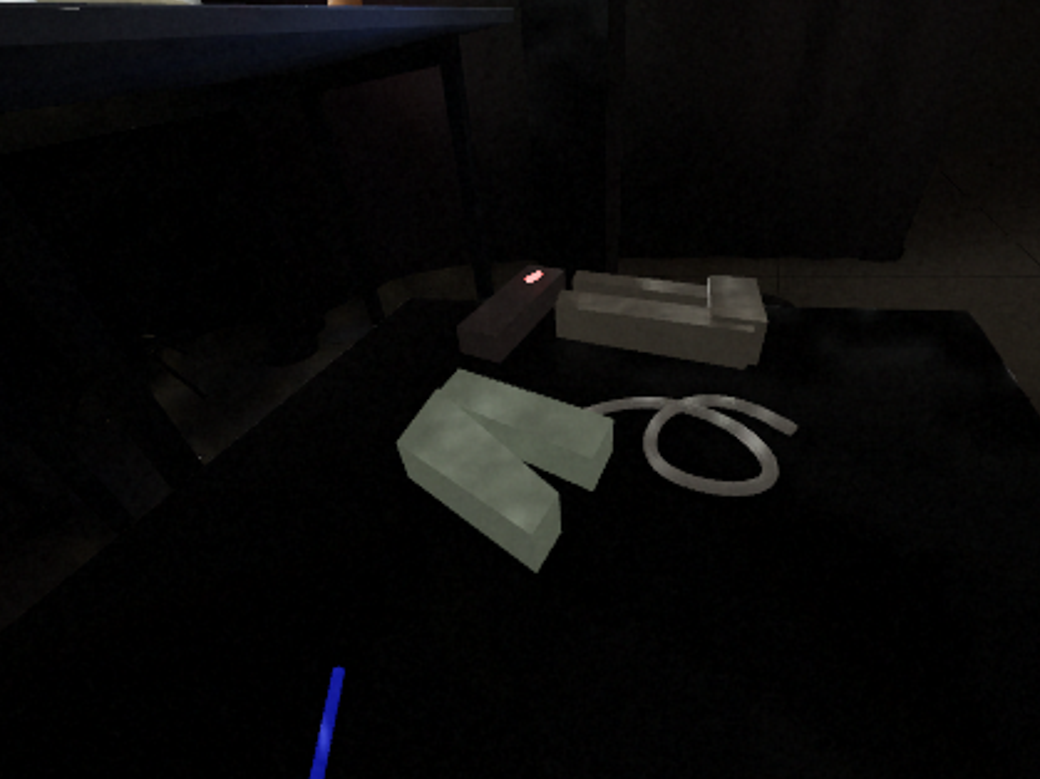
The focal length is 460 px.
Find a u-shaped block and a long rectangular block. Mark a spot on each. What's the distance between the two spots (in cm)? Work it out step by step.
U-shaped block: at (681, 326), depth: about 40.1 cm
Long rectangular block: at (520, 313), depth: about 47.9 cm
Offset in the image plane: about 13.6 cm
Depth offset = 47.9 - 40.1 = 7.8 cm
Total distance = sqrt(offset in the image plane^2 + depth offset^2) = sqrt(13.6^2 + 7.8^2) = 15.7 cm
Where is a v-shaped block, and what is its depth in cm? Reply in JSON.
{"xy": [470, 445], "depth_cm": 31.6}
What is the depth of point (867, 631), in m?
0.216
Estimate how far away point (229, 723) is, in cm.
23.2
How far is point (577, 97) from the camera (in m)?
0.784
